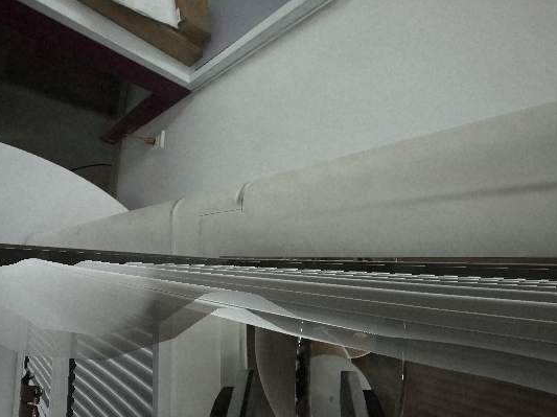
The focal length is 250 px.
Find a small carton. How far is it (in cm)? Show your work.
Pixel: (193, 20)
Edges: (176, 21), (210, 21)
Apparent size = 210 - 176 = 34 px
Physical size ≈ 9.2 cm
Depth = focal length · physical size / apparent size = 250 · 9.2 / 34 = 67.6 cm
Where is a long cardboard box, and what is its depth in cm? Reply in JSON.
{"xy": [138, 22], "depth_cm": 61.9}
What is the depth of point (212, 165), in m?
0.716
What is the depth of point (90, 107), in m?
1.181
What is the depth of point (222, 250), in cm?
12.0
